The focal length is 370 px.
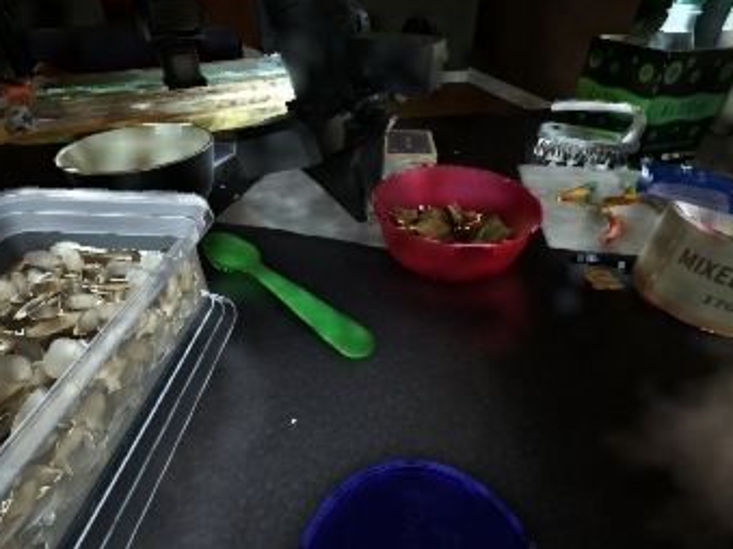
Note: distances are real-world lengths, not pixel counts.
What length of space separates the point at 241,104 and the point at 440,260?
0.592 meters

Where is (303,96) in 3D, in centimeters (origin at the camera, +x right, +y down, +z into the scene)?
(-4.4, -12.5, 25.7)

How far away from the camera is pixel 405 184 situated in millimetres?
312

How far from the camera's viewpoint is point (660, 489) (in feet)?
0.530

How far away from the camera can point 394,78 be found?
23.0cm

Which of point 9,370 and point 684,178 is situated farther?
point 684,178

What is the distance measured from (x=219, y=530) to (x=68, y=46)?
3.356 ft

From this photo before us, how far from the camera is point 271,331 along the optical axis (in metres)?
0.230

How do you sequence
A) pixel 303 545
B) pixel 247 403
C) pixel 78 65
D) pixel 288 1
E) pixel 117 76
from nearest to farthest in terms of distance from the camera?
pixel 303 545, pixel 247 403, pixel 288 1, pixel 117 76, pixel 78 65

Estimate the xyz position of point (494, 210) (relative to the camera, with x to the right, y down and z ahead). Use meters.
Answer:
(0.106, -0.054, 0.310)

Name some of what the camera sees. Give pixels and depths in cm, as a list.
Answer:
- green spoon (338, 323): 22.7 cm
- pink bowl (515, 202): 29.1 cm

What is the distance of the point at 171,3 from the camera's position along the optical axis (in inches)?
19.40

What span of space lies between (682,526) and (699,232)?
0.148 m

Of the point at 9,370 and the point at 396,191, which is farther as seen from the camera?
the point at 396,191

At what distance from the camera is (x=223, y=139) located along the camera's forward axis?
495mm

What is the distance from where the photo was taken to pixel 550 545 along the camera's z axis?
0.147 metres

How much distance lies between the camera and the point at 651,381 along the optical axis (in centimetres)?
20.2

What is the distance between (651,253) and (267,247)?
27.1 cm
